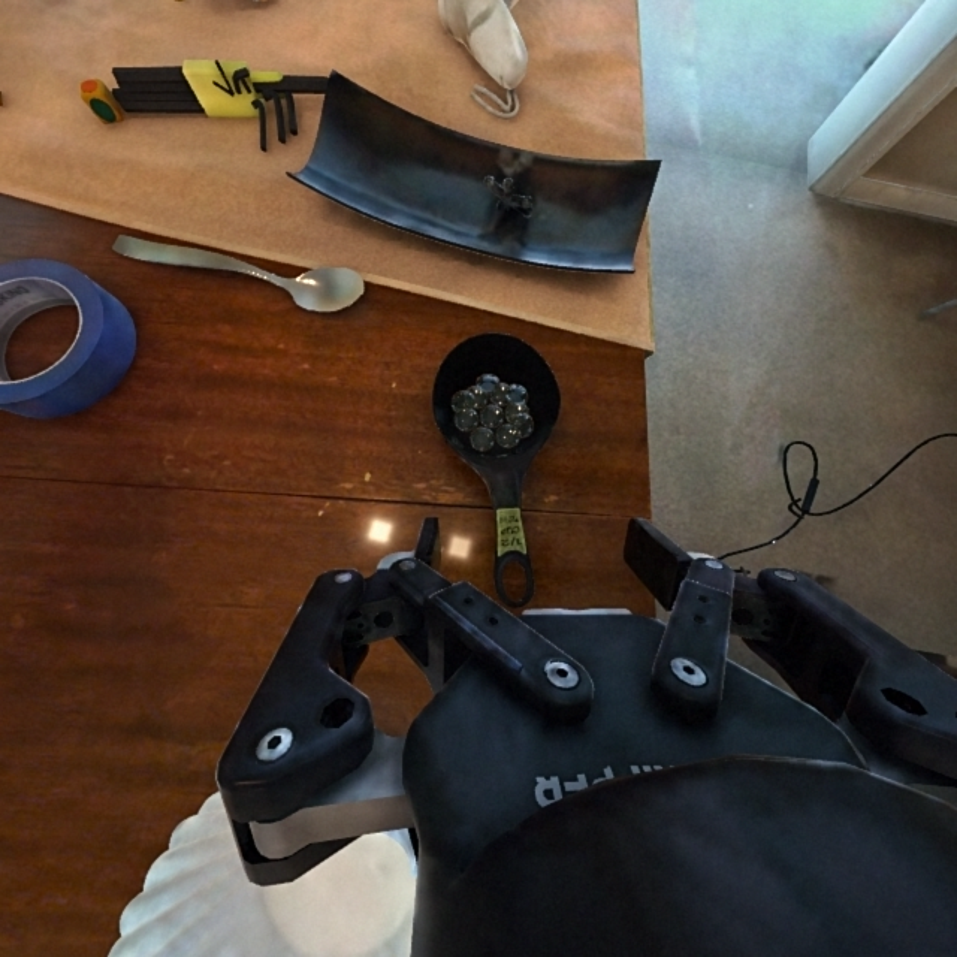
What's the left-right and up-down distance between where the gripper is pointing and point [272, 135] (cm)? Left 19.5 cm, up 26.1 cm
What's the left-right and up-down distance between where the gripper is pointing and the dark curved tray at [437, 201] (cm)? Left 5.1 cm, up 19.9 cm
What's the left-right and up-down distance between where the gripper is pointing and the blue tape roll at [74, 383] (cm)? Left 29.0 cm, up 6.1 cm
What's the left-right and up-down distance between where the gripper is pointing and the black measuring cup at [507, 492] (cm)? Left 0.6 cm, up 0.0 cm
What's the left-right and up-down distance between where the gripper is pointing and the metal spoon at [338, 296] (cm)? Left 12.7 cm, up 12.2 cm
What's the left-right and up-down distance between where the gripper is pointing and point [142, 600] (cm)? Left 24.0 cm, down 7.1 cm
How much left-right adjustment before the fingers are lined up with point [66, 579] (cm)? Left 29.0 cm
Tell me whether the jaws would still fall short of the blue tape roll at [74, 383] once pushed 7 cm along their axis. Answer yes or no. Yes
